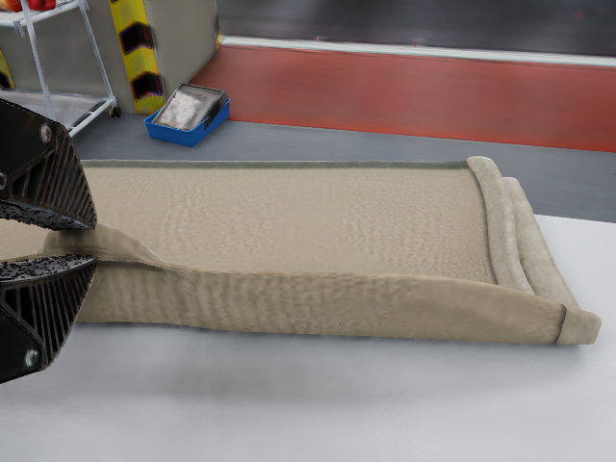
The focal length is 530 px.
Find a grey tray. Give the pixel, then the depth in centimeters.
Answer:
[209,110], 198.0 centimeters

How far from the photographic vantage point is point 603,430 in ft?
0.63

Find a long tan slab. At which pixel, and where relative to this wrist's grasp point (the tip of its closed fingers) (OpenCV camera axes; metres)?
(372,223), offset (0.118, -0.009, 0.084)

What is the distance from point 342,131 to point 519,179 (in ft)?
2.17

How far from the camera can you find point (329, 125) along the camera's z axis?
2063 millimetres

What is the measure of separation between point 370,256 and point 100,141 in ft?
6.43

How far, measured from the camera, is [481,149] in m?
1.89

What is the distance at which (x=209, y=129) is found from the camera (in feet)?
6.62

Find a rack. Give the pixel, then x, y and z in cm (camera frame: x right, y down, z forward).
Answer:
[46, 100], at (-84.6, -42.2, 173.2)

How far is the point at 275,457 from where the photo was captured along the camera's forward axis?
18.8 centimetres

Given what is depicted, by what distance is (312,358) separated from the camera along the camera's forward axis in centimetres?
22.0

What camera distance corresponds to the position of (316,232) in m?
0.28

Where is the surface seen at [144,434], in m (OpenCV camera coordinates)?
(-0.060, 0.074, 0.195)

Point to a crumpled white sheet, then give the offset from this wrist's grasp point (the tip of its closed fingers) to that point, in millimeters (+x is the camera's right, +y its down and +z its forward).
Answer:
[183, 103], offset (-377, -476, 1780)

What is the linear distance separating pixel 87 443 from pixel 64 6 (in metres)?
1.96

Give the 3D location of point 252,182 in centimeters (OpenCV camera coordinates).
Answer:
(-3.2, -2.9, 31.4)

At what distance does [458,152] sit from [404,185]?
166.3 centimetres

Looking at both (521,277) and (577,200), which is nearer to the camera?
(521,277)

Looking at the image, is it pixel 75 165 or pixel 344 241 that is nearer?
pixel 75 165

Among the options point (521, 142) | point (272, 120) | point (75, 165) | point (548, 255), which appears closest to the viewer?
point (75, 165)

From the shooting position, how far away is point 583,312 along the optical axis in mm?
204
